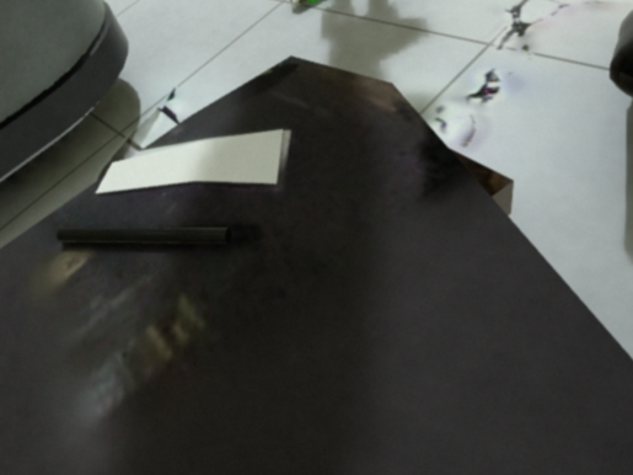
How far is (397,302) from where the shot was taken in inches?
8.30

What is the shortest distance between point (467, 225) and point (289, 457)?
13.6 cm

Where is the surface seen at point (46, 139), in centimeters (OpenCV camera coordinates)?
(-28.9, -10.5, 43.8)

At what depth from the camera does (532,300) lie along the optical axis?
0.20m

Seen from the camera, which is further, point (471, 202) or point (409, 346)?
point (471, 202)

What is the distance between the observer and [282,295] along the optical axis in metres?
0.22

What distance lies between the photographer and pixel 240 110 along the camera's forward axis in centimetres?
32.1

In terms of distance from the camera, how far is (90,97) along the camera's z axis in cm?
45.7

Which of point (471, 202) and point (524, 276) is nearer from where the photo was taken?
point (524, 276)

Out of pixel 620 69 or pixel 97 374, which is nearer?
pixel 97 374

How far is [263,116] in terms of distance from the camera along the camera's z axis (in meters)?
0.31

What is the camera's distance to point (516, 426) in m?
0.17

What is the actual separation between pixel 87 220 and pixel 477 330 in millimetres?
246

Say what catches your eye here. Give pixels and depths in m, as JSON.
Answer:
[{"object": "white paper slip", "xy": [259, 164], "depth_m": 0.280}, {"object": "black pen", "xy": [92, 234], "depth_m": 0.265}]

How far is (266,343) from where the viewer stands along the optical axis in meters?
0.21

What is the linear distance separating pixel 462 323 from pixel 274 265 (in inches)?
3.71

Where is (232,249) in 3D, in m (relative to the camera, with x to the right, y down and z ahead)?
(-0.048, 0.007, 0.247)

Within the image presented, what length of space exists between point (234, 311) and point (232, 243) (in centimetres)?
4.4
